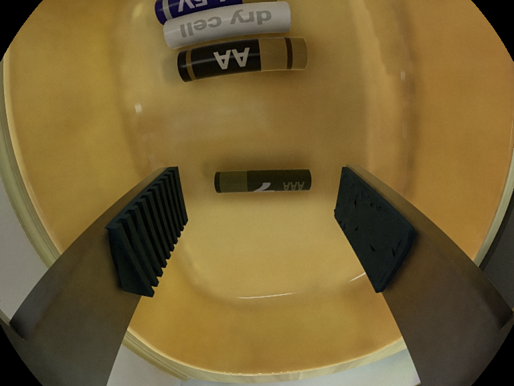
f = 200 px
left or right to line up w/ the small dark battery @ (232, 181)?
=> Left.
Report fingertip-to-white battery @ (264, 16) range.
=> 2.7in.
Checking: how far is the small dark battery @ (232, 181) from my camera right now?
=> 3.4in.
sideways + vertical offset from gripper axis to the spot at (210, 112)
=> 0.8in left, then 1.2in up.
What left-right and up-down translation of the end effector aligns it with the spot at (383, 90), leaving depth alone?
=> 2.4in right, then 1.8in up.
State the gripper-frame displacement from the fingertips to the spot at (425, 133).
=> 3.3in right, then 1.1in up, then 0.4in forward.
gripper pushed 1.6in where it points... still short of the spot at (210, 112)? Reply YES or NO.
=> NO.
Suppose you drive the end effector forward by 0.39in. Would you still come up short of the spot at (383, 90)? Reply YES or NO.
=> YES.
